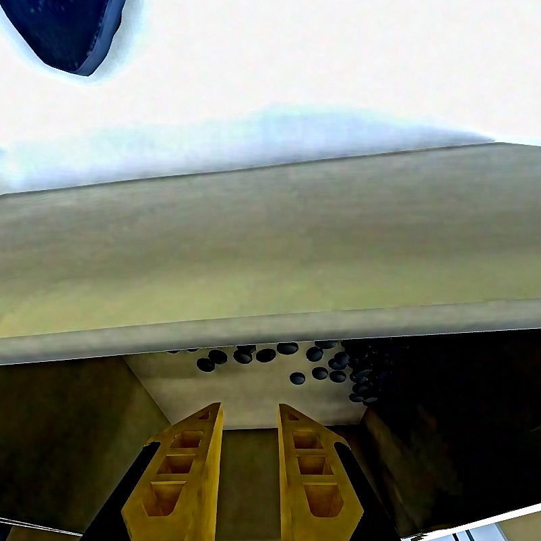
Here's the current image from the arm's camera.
- How far must I translate sideways so my jaws align with the spot at (341, 401)? [m] Positive means right.
= 0.069
- Determine the left-right offset of the spot at (191, 387) from the fingertips. [m] Use signs: + is right.
= -0.043
- Is the spot at (172, 372) less than 0.029 m from where the fingers end? Answer yes or no.
= No
- How much more must the gripper move forward for its fingers to be level with the spot at (191, 387)? [m]
= 0.034
